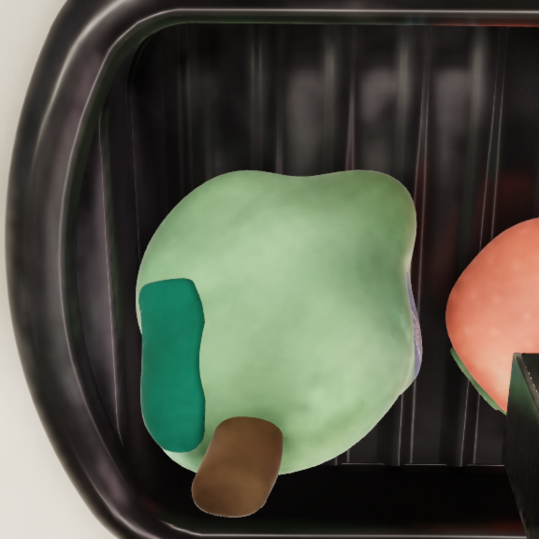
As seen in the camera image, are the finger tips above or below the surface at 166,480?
Above.

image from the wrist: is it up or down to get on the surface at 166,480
down

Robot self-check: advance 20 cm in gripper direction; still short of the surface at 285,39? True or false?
False.

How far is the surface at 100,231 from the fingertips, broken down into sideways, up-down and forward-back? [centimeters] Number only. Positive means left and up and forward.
[3.7, 0.3, 5.3]

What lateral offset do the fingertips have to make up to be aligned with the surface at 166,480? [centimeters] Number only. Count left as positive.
2.6

